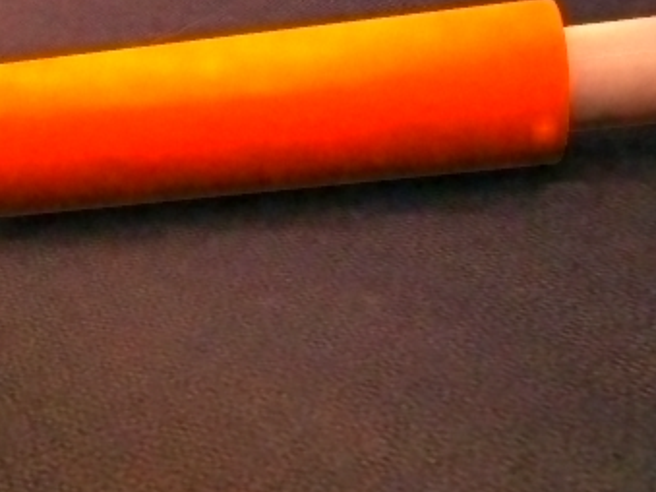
Operator: Is the spot at pixel (391, 343) or the spot at pixel (177, 8) the nearer one?
Robot: the spot at pixel (391, 343)
Operator: Along the viewing direction, how far away is the spot at pixel (368, 448) in centimetres? A rough figure will do. Say it as you would aloud.
Robot: ten centimetres
Operator: Between the spot at pixel (47, 390) and the spot at pixel (10, 215), which is nearer the lens?
Robot: the spot at pixel (47, 390)
Operator: what depth is the spot at pixel (268, 258) at
Measure in centimetres. A rough figure will do. Say it as you would aloud.
Robot: twelve centimetres
Operator: What's the z-distance of the spot at pixel (258, 372) from the camera in centimetres? A rough figure will do. Say it as you would aloud.
Robot: eleven centimetres
Operator: how far is the spot at pixel (268, 258) from the spot at pixel (391, 343) in real life
Measure in centimetres. A rough figure will do. Say it as you would aloud.
Robot: two centimetres
